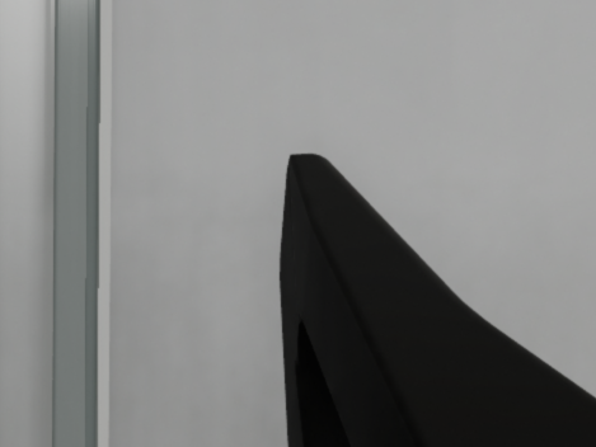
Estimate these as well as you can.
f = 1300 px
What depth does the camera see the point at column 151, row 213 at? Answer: I'd say 17.3 cm.
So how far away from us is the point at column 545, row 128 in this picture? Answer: Estimated at 17.7 cm.
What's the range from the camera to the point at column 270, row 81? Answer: Maybe 17.3 cm.
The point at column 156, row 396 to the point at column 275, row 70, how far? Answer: 4.7 cm
